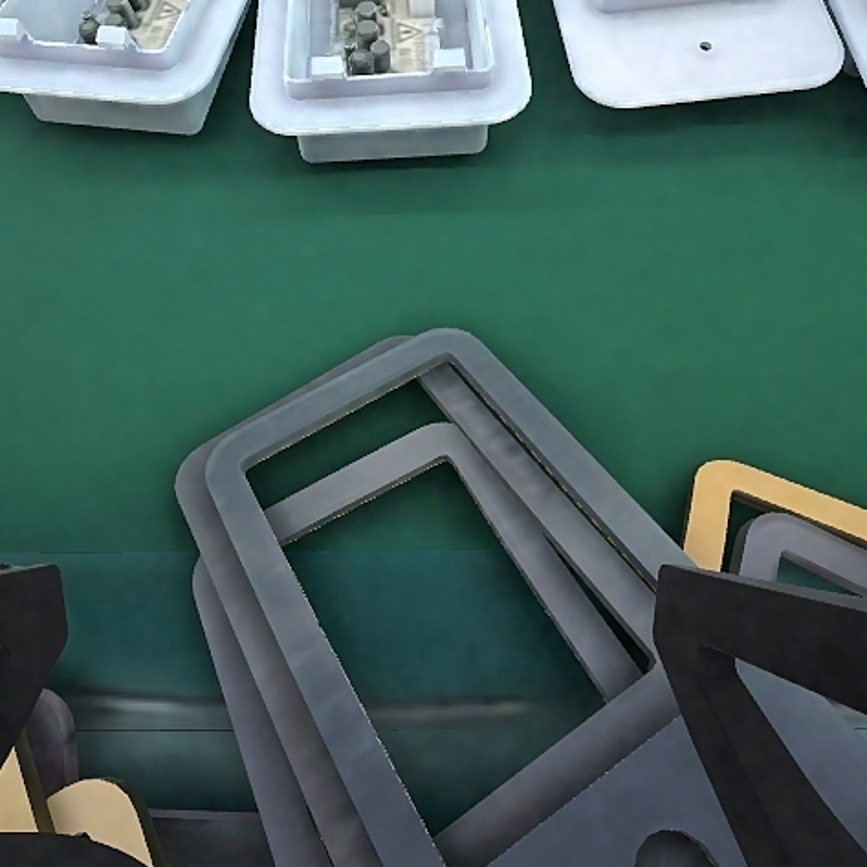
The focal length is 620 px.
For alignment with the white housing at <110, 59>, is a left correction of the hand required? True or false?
true

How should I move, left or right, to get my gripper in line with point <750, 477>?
That's right.

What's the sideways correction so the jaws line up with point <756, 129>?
Should be 152 millimetres to the right.

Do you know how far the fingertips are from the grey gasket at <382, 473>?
About 88 millimetres.

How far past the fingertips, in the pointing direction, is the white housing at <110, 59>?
157 millimetres in the pointing direction.

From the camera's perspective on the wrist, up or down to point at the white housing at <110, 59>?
Looks like up.

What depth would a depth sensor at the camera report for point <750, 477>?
I'd say 191 millimetres.

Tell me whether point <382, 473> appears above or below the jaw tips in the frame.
In the frame, point <382, 473> is above the jaw tips.

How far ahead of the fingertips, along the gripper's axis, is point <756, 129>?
About 176 millimetres.

